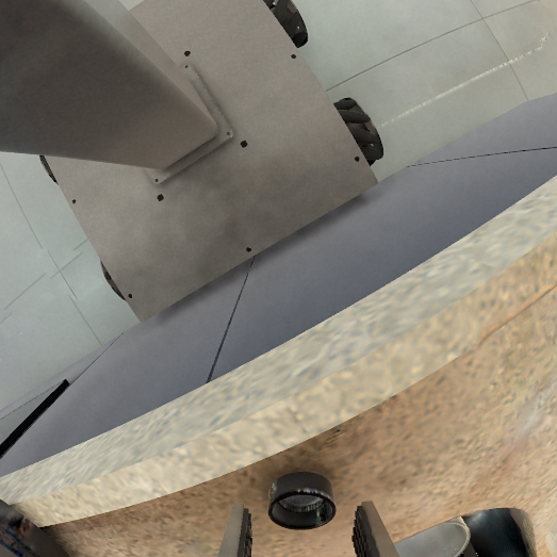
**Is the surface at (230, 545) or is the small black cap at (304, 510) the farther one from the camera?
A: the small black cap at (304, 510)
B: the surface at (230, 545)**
A: the small black cap at (304, 510)

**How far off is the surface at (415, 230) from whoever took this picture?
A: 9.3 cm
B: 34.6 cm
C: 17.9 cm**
B: 34.6 cm

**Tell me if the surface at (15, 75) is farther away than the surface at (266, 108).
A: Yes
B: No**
B: No

